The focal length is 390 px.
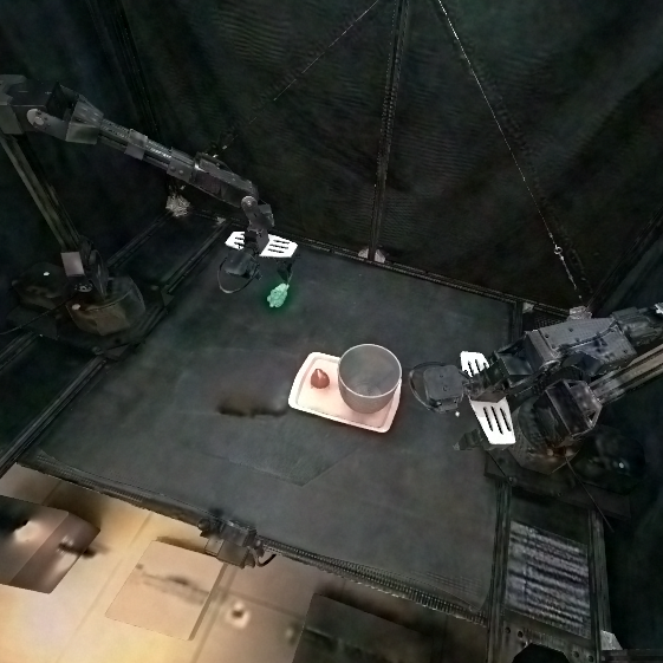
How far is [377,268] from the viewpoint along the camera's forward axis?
1.10m

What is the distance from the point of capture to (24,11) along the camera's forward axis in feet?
2.49

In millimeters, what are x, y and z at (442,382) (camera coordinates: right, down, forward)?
(155, 67, 499)

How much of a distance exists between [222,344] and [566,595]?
822 millimetres

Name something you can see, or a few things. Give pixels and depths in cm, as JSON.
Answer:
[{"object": "grey bin", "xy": [370, 368], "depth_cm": 83.6}]

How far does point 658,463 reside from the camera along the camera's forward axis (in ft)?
2.15

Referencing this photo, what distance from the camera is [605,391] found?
0.58 metres

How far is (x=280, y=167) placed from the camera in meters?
1.03

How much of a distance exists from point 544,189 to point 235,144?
0.75 metres

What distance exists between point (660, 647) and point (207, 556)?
3.882 ft

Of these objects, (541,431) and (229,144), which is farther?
(229,144)

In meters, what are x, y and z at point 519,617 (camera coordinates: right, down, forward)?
(0.311, 0.460, 0.583)

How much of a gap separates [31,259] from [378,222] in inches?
30.41

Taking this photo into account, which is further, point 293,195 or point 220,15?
point 293,195

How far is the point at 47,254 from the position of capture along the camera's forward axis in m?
0.98

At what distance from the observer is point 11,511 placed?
4.101 ft

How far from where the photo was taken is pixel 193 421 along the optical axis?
0.81m

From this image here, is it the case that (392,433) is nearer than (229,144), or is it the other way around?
(392,433)
